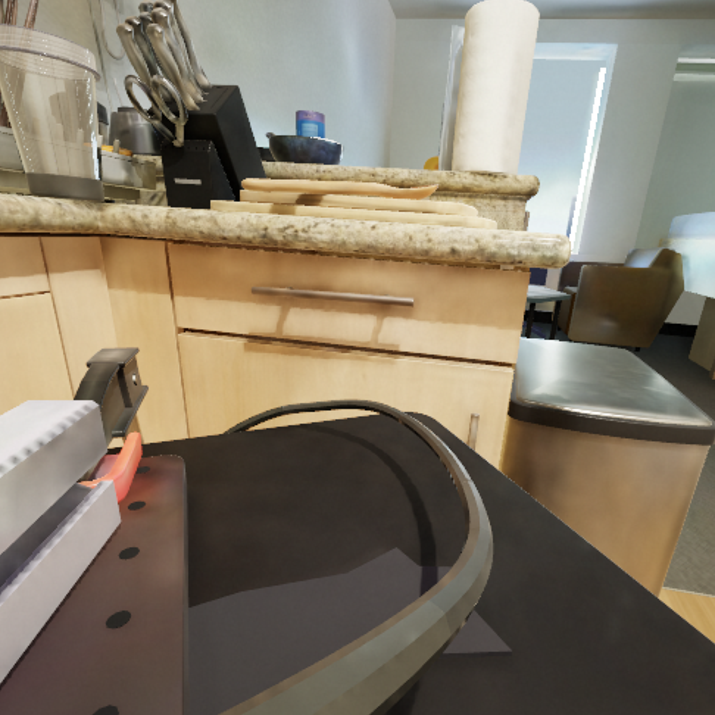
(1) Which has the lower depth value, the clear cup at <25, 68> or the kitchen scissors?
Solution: The clear cup
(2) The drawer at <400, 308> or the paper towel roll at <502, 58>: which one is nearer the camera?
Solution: The drawer
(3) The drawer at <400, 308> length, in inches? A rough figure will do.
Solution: About 18 in
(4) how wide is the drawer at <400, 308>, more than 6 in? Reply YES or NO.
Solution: NO
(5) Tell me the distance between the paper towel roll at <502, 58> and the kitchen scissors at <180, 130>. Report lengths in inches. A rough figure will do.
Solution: About 23 in
